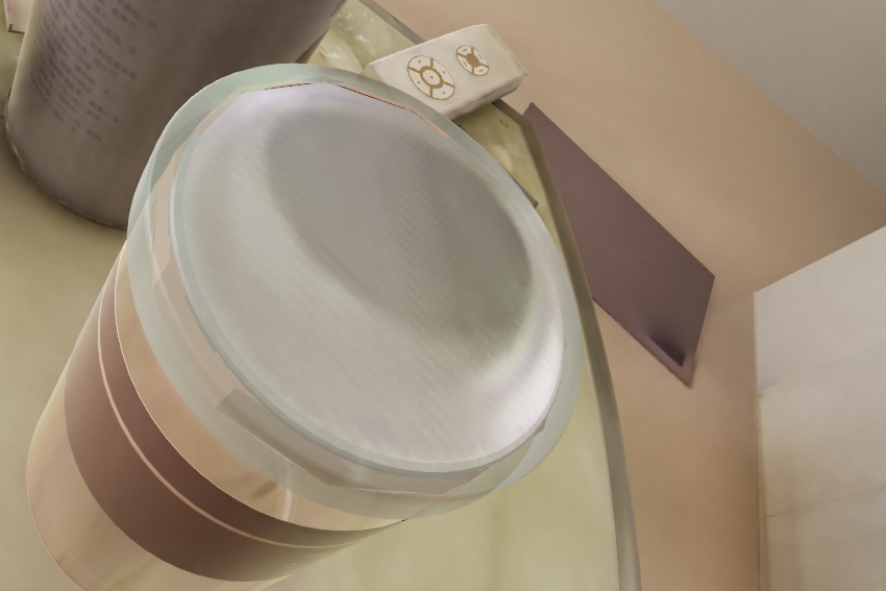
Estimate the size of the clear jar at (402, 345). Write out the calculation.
Physical span ≈ 10.2 cm
Edge pixels: (173, 116), (529, 472)
Span in the image = √((529 − 173)² + (472 − 116)²) = 503 px
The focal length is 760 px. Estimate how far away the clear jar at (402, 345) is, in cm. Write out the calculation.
Distance from the camera = focal length × physical span / span in the image = 760 × 10.2 / 503 = 15.4 cm
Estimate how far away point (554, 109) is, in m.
2.086
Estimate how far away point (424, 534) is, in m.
0.329
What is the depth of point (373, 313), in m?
0.154
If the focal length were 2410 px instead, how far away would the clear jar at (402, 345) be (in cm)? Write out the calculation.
Distance from the camera = focal length × physical span / span in the image = 2410 × 10.2 / 503 = 48.9 cm
